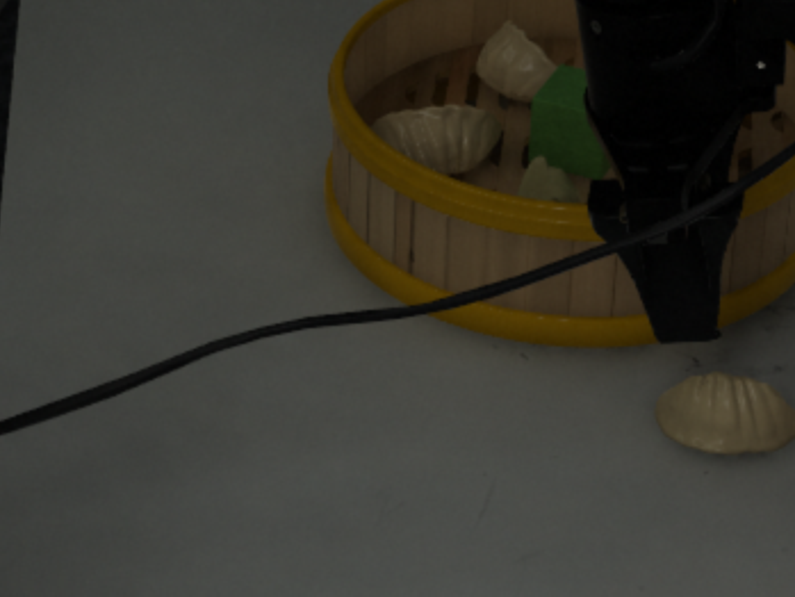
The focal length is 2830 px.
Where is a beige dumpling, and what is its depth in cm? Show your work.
Pixel: (698, 424)
Opposite edges: (724, 455), (733, 376)
Span in pixels = √((733 − 724)² + (455 − 376)²) = 80 px
Physical span ≈ 3.1 cm
Depth = focal length × physical span / span in pixels = 2830 × 3.1 / 80 = 109.7 cm
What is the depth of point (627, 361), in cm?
115.3
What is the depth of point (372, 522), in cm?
105.2
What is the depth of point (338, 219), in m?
1.207
